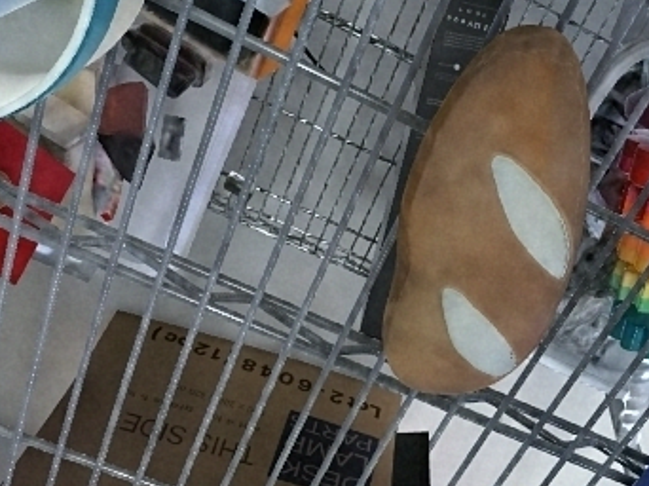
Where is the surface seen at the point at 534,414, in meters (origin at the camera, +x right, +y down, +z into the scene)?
(0.105, 0.086, 0.362)

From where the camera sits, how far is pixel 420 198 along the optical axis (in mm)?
251

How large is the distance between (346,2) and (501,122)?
0.78 m

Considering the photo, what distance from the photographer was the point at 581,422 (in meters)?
1.17

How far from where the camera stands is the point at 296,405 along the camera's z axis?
112.6 cm

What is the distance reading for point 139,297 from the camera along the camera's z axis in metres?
1.22

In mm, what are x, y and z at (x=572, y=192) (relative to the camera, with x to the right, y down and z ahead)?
(81, -16, 242)

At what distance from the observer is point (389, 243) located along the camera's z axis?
1.013 feet

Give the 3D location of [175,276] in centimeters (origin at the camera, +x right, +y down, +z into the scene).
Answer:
(-6.3, 1.6, 34.9)

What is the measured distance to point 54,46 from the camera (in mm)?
297

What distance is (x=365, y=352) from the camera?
35.5 centimetres

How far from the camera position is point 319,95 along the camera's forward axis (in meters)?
1.03

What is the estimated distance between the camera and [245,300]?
355mm
